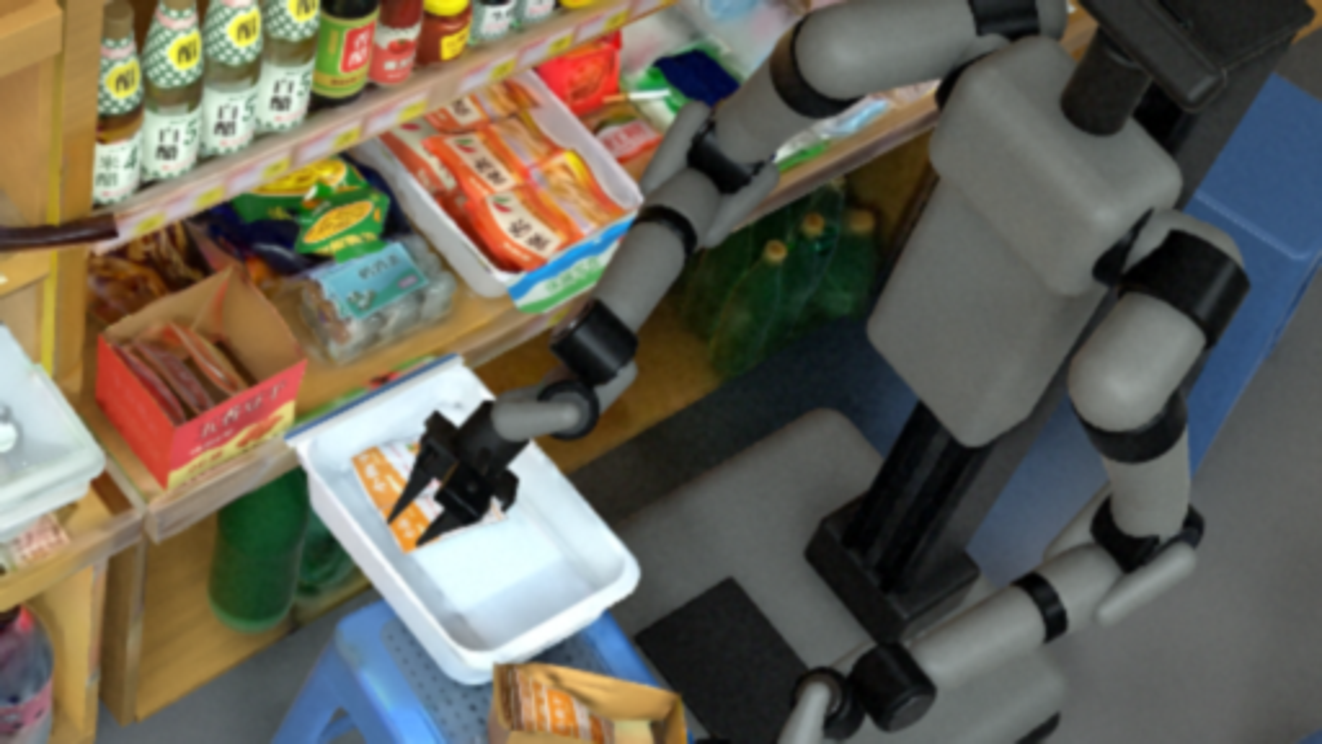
Input: gripper aperture needed for the clear egg pack at (367,300)?
(A) 0.09 metres
(B) 0.03 metres
(C) 0.06 metres
(D) 0.05 metres
Output: (A)
Input: What is the real-world size of the clear egg pack at (367,300) at its longest?
(A) 0.04 metres
(B) 0.15 metres
(C) 0.30 metres
(D) 0.08 metres
Output: (B)
Input: how far is the clear egg pack at (367,300) from the white plastic tray at (515,605) in real life
(A) 0.58 metres
(B) 0.35 metres
(C) 0.22 metres
Output: (B)
Input: How far into the scene is the dark pan handle at (96,231), counting from the camera?
(A) 3.66 metres
(B) 2.15 metres
(C) 1.26 metres
Output: (B)
Input: Find the distance between the clear egg pack at (367,300) and the camera.
(A) 2.55 metres
(B) 1.26 metres
Output: (A)
